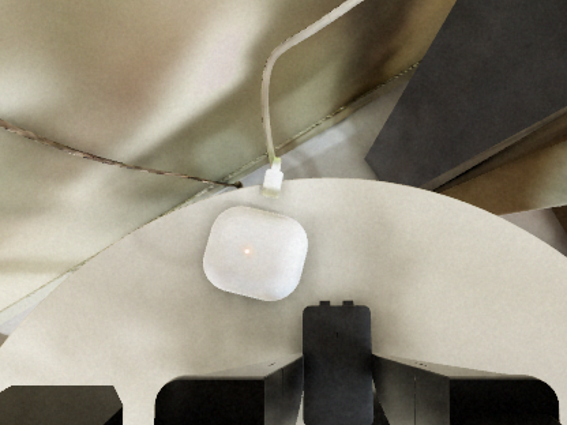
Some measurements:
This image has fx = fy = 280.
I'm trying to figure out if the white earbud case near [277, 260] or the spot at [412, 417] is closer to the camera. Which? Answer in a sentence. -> The spot at [412, 417] sits closer.
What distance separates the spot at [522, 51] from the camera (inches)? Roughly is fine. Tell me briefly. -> Looks like 9 inches.
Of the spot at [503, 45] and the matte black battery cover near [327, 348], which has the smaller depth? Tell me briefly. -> the matte black battery cover near [327, 348]
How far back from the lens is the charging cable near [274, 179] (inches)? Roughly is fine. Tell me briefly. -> Approximately 7 inches.
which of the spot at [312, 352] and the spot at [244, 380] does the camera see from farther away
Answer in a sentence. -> That's the spot at [312, 352].
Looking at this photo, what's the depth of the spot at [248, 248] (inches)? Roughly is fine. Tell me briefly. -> Maybe 6 inches.
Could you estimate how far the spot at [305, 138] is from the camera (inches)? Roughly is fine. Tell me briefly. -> 30 inches.
